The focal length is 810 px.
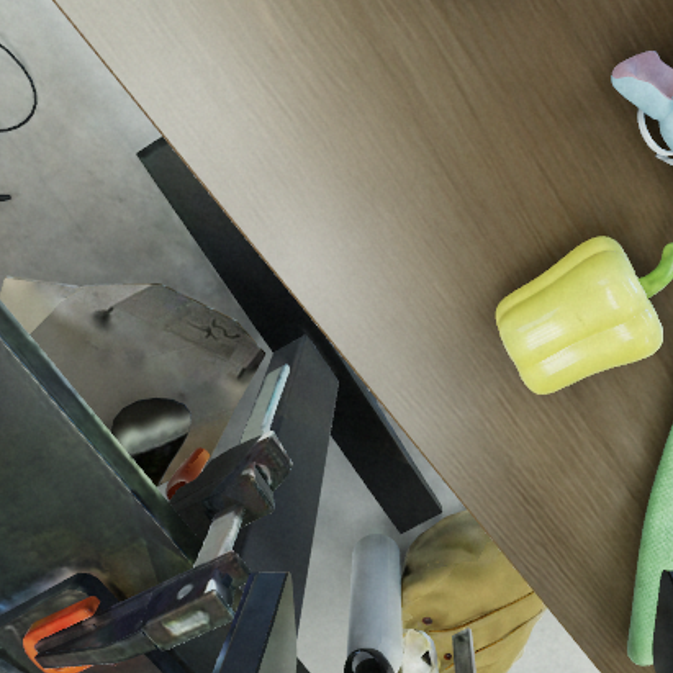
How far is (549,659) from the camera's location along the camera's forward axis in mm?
1251

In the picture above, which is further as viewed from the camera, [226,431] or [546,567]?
[226,431]

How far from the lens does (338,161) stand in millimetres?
315

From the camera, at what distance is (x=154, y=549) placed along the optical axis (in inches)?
14.72

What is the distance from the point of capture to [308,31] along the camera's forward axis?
0.984ft

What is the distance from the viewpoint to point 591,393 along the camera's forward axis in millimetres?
339

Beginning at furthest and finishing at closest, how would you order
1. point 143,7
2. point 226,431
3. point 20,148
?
point 226,431 → point 20,148 → point 143,7

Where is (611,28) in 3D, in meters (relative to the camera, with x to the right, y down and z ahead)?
(0.099, -0.111, 0.291)

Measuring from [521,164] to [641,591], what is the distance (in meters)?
0.20

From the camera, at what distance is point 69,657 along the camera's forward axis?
1.165 ft

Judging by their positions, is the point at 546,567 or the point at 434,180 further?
the point at 546,567

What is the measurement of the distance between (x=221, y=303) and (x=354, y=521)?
371 millimetres

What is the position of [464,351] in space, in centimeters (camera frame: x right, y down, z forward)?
(5.4, 0.6, 33.7)

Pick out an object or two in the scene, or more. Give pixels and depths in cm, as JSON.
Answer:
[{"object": "yellow pepper", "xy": [596, 305], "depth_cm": 28.1}]

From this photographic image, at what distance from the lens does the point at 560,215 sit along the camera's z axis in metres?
0.31

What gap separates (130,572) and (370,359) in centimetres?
15.1

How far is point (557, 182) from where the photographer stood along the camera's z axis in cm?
31.0

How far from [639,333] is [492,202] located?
7.7 centimetres
